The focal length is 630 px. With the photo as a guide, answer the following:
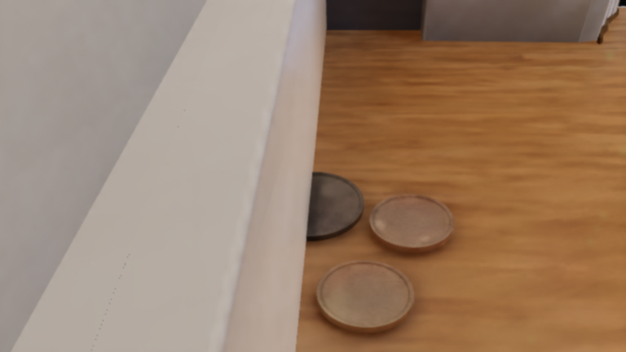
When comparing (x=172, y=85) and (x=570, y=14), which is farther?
(x=570, y=14)

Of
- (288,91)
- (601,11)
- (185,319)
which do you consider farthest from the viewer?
(601,11)

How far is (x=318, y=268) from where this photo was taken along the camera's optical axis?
5.35 inches

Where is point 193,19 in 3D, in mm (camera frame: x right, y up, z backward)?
(-19, 25, -101)

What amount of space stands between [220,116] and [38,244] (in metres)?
0.030

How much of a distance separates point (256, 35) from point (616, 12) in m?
0.196

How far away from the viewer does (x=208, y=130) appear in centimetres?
7.5

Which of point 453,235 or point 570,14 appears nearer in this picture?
point 453,235

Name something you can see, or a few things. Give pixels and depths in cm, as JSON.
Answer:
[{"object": "coin", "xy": [337, 197], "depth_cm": 15.3}]

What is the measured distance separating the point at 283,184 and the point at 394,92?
11.4 centimetres

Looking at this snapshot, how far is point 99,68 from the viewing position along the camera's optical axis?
65mm

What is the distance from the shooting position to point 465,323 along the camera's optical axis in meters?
0.122

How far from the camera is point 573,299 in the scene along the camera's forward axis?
0.126 metres

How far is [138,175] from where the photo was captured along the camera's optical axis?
0.068 m

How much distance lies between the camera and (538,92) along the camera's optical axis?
19.6 cm

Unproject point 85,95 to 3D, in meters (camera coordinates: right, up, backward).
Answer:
(-0.022, 0.008, -0.062)

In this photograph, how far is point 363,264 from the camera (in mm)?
133
